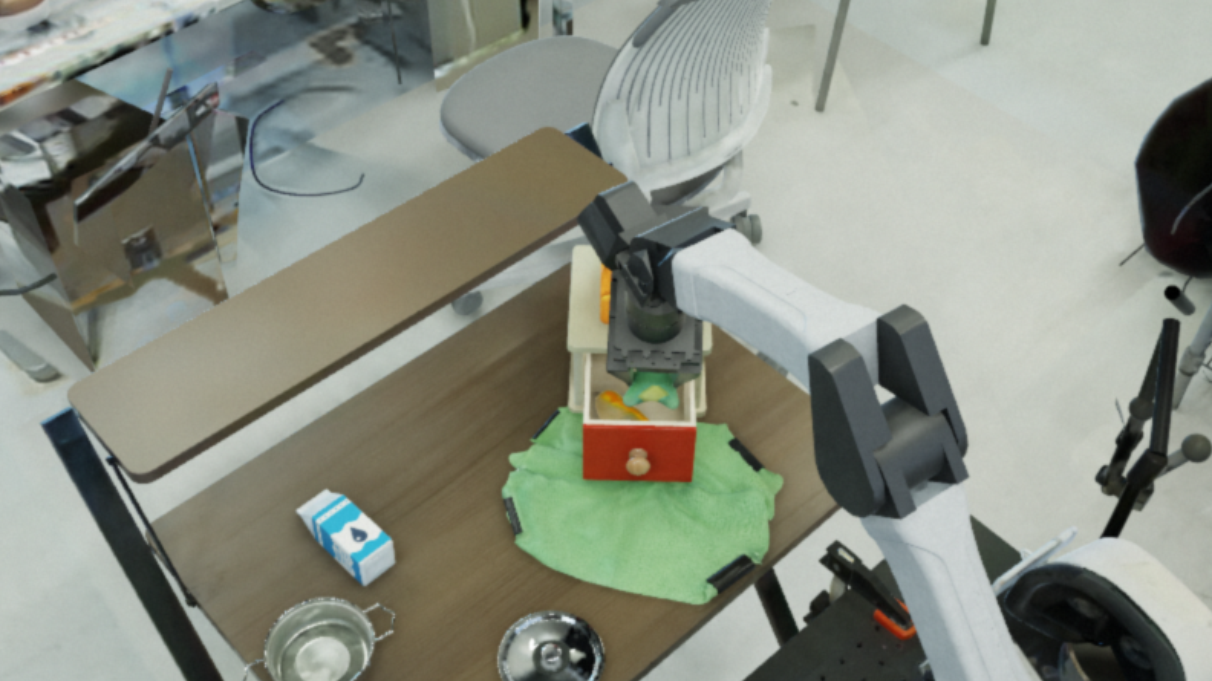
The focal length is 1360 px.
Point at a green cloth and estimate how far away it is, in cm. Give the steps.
Position in the image: (720, 516)
Opposite edges: (509, 474), (767, 526)
Apparent size = √((767 - 509)² + (526 - 474)²) = 263 px
Actual size ≈ 26.6 cm
Depth = focal length × actual size / apparent size = 1360 × 26.6 / 263 = 137.6 cm
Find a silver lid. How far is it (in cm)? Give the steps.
Position in the image: (566, 664)
Opposite edges: (499, 651), (604, 651)
Apparent size = 604 - 499 = 105 px
Actual size ≈ 9.7 cm
Depth = focal length × actual size / apparent size = 1360 × 9.7 / 105 = 125.6 cm
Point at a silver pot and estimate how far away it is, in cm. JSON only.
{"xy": [314, 632], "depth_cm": 126.9}
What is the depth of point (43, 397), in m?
2.378
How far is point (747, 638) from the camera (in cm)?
206.4
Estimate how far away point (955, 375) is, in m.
2.452
